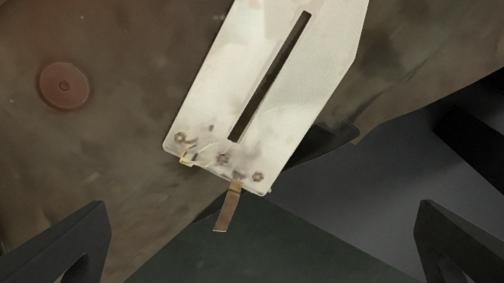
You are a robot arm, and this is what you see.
Operator: How far are you from the pinkish-brown disc? Measure from the fingertips. Measure in inches. Reply in plain English.
Robot: roughly 6.7 inches
Operator: Tell me the sideways distance I'd have to cover to line up with the spot at pixel column 276, row 55. Measure in inches. Reply in plain English.
Robot: Estimate: 0.4 inches right.
Operator: How far away does the spot at pixel column 276, row 55 sit from the point where this was shot in inches? Reply in plain English.
Robot: The depth is 8.7 inches.
Operator: In the direction the gripper is pointing, how far off is the spot at pixel column 298, row 91 in inches? Reply in plain English.
Robot: I'd say 4.9 inches.
Operator: Vertical misalignment, gripper frame, to the spot at pixel column 276, row 55: how much and which way in inches? Reply in plain English.
Robot: Looks like 0.2 inches up.
Operator: From the wrist camera, does the spot at pixel column 298, row 91 show up left or right of the gripper? Reply in plain English.
Robot: I'm going with right.
